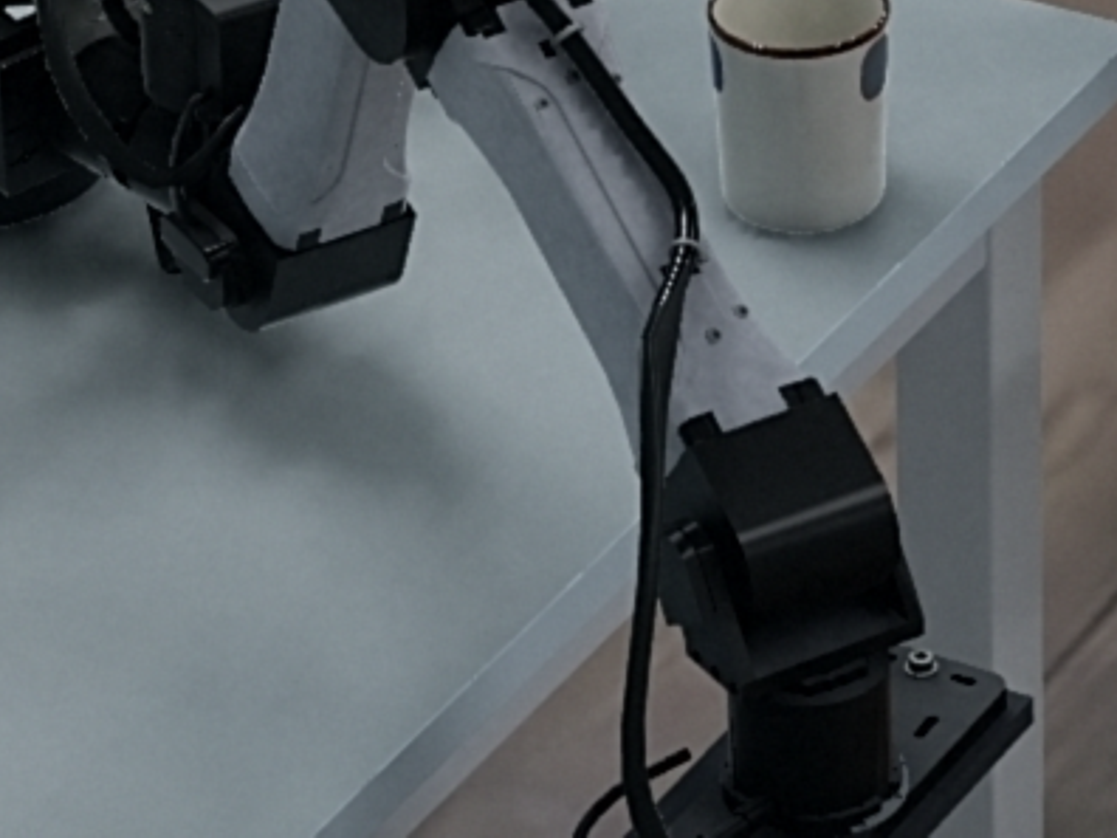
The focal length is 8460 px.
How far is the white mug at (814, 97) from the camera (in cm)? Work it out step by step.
True span ≈ 7.2 cm
Opposite edges: (714, 97), (884, 97)
Span in pixels = 884 - 714 = 170 px
Distance from the camera = focal length * true span / span in pixels = 8460 * 7.2 / 170 = 358.3 cm
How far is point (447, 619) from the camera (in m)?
3.370
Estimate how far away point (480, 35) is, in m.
3.242
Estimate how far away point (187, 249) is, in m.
3.482
